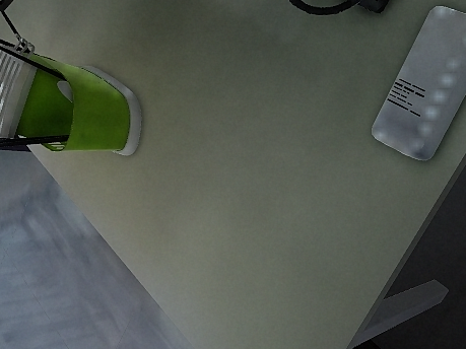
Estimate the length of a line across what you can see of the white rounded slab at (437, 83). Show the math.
Actual size ≈ 7.3 cm
Endpoints: (402, 66), (464, 97)
Size in the image = √((464 - 402)² + (97 - 66)²) = 69 px
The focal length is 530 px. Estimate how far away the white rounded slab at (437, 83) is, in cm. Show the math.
Distance = focal length · actual size / size in the image = 530 · 7.3 / 69 = 56.1 cm
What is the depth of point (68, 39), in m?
1.038
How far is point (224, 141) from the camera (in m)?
0.773
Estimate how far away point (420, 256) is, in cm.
129.9
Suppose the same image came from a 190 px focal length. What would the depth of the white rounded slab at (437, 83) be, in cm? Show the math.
Distance = focal length · actual size / size in the image = 190 · 7.3 / 69 = 20.1 cm
